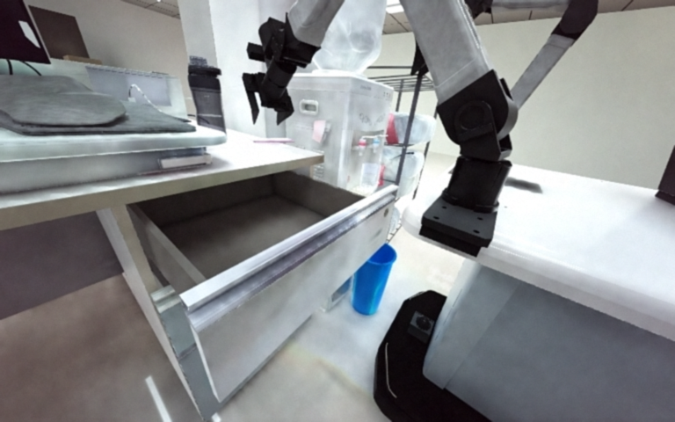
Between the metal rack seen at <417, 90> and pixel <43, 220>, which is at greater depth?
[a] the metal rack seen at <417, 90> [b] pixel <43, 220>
[a] the metal rack seen at <417, 90>
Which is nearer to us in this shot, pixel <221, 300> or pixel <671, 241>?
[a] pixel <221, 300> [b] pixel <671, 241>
[a] pixel <221, 300>
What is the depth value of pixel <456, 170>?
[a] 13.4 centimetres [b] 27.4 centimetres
[b] 27.4 centimetres
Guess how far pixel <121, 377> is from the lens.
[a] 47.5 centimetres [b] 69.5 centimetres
[b] 69.5 centimetres
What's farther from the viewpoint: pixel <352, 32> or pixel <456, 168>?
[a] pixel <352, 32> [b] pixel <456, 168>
[a] pixel <352, 32>
